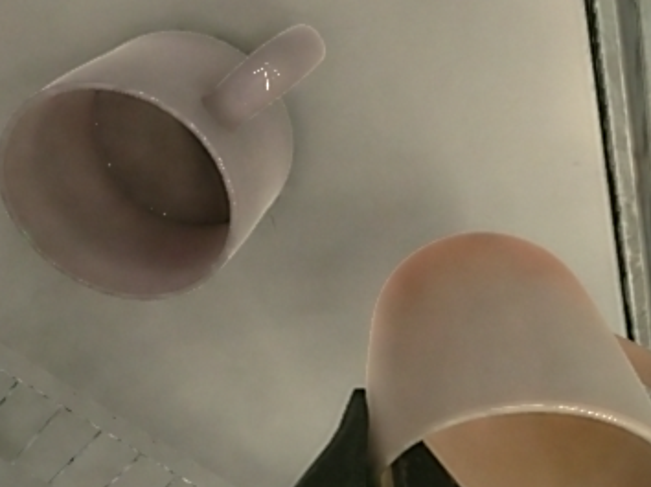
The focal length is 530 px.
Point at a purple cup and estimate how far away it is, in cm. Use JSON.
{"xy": [142, 149], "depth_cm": 27.3}
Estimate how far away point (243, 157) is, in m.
0.204
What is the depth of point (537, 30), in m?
0.248
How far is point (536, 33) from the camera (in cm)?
24.8
